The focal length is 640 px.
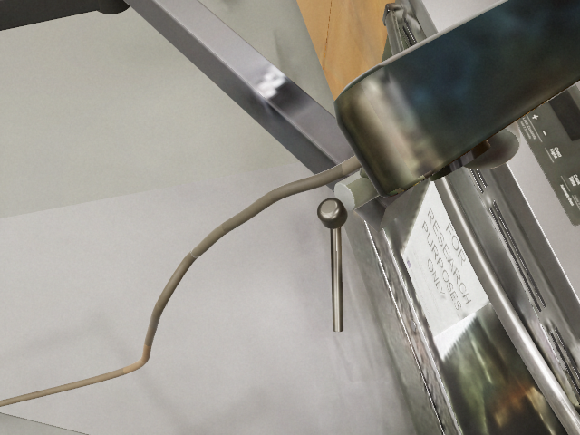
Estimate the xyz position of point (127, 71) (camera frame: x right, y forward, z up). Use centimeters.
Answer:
(-49.1, 192.6, 44.2)

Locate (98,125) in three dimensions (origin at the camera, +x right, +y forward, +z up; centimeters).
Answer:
(-54.6, 181.7, 26.2)

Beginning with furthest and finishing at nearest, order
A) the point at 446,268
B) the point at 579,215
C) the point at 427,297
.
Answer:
1. the point at 427,297
2. the point at 446,268
3. the point at 579,215

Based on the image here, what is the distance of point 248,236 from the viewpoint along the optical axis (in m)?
1.652

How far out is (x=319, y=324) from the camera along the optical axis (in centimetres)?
153.7

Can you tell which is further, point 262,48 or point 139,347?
point 262,48

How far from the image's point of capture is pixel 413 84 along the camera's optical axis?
7.11 inches

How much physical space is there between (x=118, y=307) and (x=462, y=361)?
85.6cm

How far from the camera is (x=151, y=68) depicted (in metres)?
1.935

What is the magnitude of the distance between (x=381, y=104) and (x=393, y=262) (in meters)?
1.129

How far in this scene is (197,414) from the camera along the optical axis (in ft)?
4.652

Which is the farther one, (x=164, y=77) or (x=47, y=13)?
(x=164, y=77)

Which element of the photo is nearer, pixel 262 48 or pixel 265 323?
pixel 265 323

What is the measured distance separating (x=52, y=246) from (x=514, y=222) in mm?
1209

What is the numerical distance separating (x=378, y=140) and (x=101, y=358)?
4.643 ft

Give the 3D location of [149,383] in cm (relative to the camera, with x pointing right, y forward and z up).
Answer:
(-32.0, 144.8, -37.8)

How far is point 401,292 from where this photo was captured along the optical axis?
127.3 centimetres

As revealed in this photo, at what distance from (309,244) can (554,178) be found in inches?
39.58

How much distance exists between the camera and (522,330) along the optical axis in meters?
0.727

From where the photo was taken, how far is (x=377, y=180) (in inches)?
7.50

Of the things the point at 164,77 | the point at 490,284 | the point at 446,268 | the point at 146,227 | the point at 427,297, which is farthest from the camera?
the point at 164,77

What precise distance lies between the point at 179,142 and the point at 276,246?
1.397 feet

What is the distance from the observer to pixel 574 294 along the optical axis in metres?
0.622
